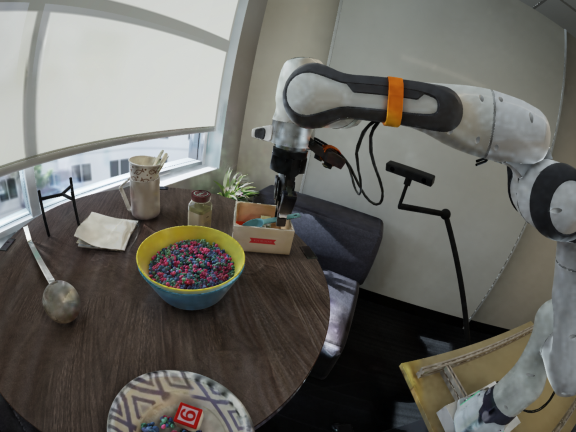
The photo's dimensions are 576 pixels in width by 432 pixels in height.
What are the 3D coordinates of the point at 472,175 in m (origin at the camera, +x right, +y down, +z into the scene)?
(1.262, -0.278, 1.359)

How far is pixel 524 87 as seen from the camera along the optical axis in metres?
0.98

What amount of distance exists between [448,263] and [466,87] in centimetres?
176.4

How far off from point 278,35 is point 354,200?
1350 millimetres

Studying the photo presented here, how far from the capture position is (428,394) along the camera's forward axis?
1.683ft

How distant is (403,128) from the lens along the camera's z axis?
4.734 feet

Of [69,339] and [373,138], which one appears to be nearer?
[69,339]

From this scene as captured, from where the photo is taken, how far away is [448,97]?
238 millimetres

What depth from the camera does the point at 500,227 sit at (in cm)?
137.5

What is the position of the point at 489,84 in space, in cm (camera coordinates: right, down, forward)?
(133.8, -87.5, 110.3)

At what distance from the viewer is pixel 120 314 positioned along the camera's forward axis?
300 millimetres

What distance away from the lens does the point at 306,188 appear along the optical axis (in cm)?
182.4

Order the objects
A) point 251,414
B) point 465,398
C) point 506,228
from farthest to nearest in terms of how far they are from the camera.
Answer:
1. point 506,228
2. point 465,398
3. point 251,414

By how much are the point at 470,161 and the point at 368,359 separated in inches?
58.76

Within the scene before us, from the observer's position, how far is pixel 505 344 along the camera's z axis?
0.65 m

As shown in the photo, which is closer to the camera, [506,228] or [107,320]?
[107,320]

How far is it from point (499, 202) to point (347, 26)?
63.95 inches
